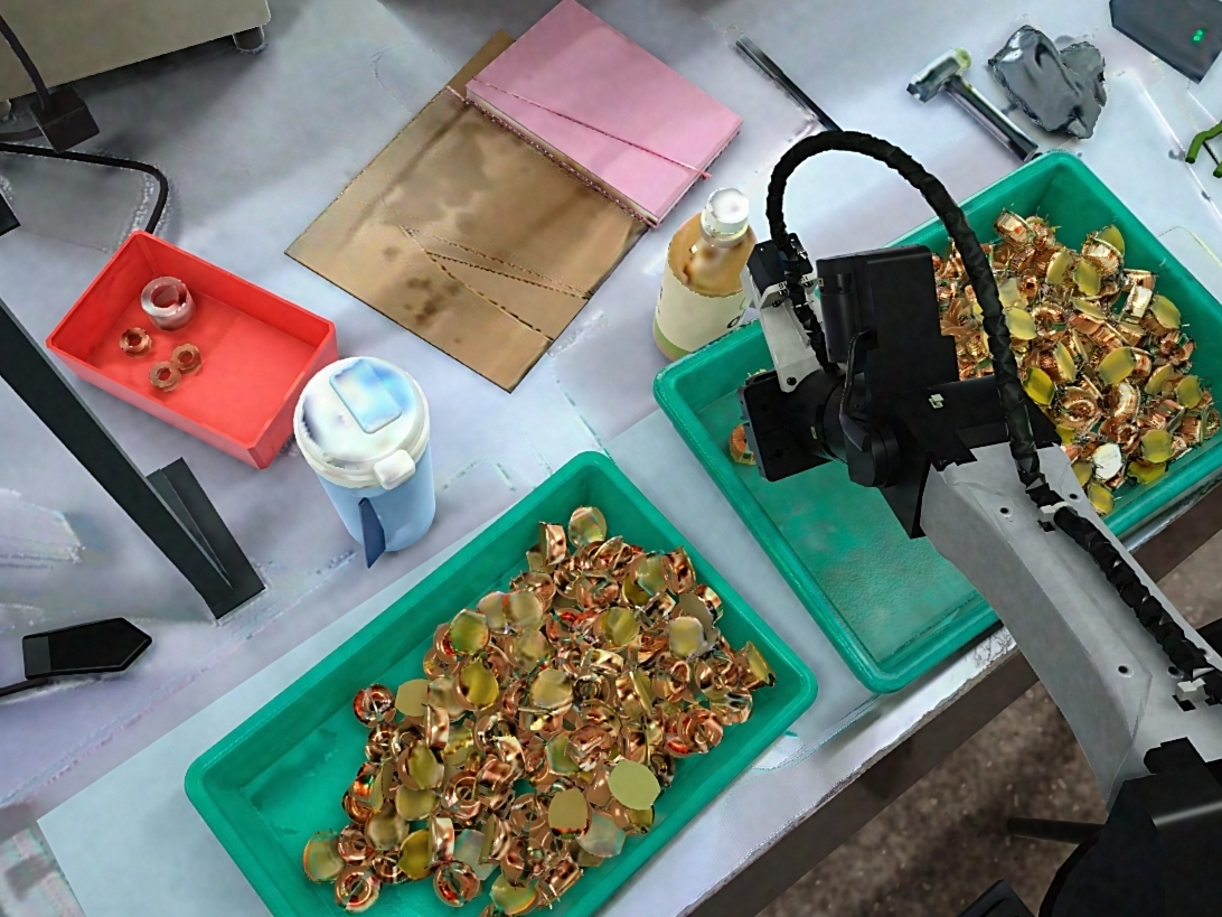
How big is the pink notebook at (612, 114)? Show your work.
Physical span: about 22.1 cm
Opposite edges: (512, 44), (705, 180)
Span in the image = sqrt((705 - 512)^2 + (180 - 44)^2) = 236 px
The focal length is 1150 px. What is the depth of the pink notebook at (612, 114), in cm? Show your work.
Distance = focal length * physical span / span in the image = 1150 * 22.1 / 236 = 107.7 cm
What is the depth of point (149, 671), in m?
0.846
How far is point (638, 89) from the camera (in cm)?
105.5
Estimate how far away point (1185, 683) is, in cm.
41.7
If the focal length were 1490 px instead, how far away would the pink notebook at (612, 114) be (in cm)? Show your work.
Distance = focal length * physical span / span in the image = 1490 * 22.1 / 236 = 139.5 cm
